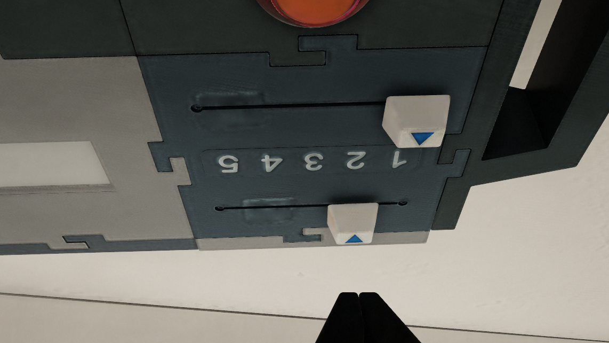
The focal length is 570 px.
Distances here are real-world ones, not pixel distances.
The distance separating the point at (575, 284) and the point at (178, 23) is roughly 44.8 centimetres.
The point at (178, 23) sits 15.3 centimetres from the camera.
Between the point at (383, 54) and the point at (334, 251), the one that comes first in depth is the point at (383, 54).
The estimated depth of the point at (575, 284) from the camera is 48.7 centimetres.
The point at (518, 149) has a depth from the camera of 20.3 centimetres.
From the lens, the point at (200, 279) is about 46.0 centimetres away.
A string stretched from the point at (410, 116) to the point at (334, 251) would measure 27.3 centimetres.
